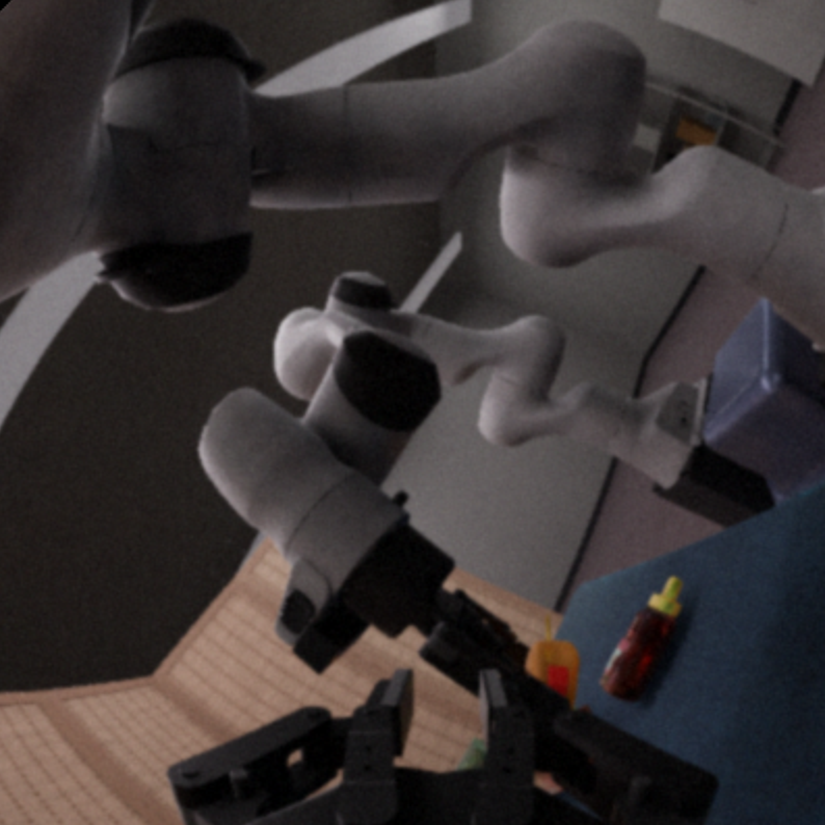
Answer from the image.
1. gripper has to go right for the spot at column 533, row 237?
Yes
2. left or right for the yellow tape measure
Right
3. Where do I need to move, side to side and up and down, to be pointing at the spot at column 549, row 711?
Right 0.062 m / down 0.058 m
